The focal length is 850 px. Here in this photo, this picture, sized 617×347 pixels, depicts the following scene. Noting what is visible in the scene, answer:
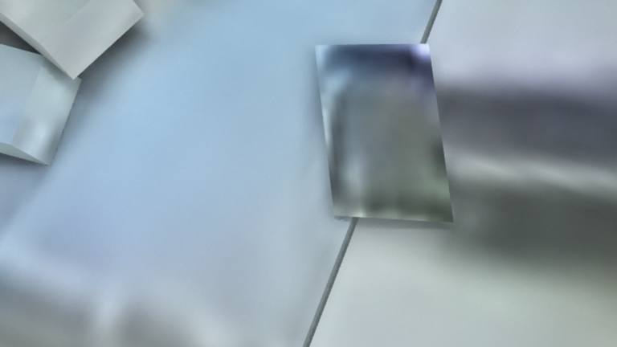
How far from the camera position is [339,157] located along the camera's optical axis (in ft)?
0.814

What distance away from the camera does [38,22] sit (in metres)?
0.255

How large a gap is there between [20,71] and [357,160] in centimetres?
10.7

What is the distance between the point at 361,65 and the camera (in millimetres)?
259

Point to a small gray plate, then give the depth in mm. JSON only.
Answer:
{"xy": [362, 104], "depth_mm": 254}

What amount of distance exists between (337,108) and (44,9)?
0.308 feet

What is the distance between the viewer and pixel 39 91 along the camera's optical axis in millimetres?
259

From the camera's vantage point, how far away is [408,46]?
0.855ft

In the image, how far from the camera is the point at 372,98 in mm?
255

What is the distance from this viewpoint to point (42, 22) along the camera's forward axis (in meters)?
0.255

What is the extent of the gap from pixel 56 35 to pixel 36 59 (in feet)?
0.043

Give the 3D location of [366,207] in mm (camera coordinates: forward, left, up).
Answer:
(242, -17, -10)

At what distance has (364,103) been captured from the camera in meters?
0.254

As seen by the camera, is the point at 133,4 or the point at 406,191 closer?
the point at 406,191

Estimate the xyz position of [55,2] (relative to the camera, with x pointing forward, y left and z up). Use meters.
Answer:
(0.258, 0.077, 0.052)
